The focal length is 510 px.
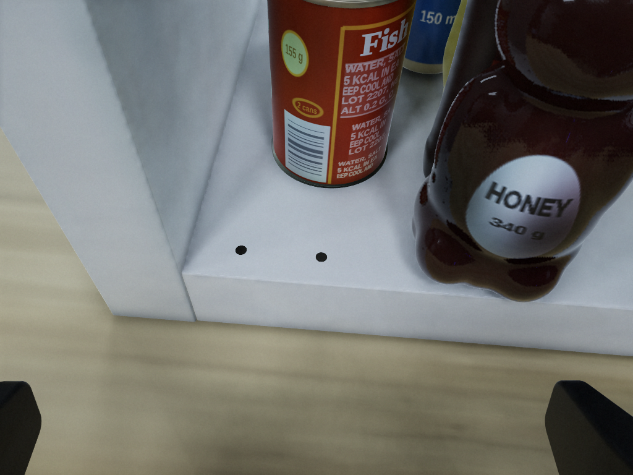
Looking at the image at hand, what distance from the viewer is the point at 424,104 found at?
0.262 m

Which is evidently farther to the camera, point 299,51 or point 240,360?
point 240,360

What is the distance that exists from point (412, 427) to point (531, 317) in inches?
2.51

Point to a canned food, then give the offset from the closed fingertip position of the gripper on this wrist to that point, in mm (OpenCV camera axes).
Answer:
(316, 86), offset (4, -82, 97)

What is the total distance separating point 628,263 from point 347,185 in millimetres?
118

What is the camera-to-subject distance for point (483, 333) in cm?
21.4

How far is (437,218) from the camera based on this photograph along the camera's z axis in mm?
174

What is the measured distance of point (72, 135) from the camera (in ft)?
0.465

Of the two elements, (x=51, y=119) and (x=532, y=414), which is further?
(x=532, y=414)

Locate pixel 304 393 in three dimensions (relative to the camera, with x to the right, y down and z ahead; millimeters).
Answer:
(-5, 63, 206)

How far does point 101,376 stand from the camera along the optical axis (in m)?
0.208

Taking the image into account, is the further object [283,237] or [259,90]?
[259,90]

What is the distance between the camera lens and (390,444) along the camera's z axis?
19.5 centimetres

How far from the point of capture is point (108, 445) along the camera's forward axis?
19.2 cm

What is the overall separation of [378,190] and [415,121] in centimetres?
5.2

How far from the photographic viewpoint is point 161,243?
0.180 m

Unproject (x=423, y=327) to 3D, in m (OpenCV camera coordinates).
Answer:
(0.045, 0.038, 0.214)

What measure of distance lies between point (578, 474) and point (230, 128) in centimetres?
20.9
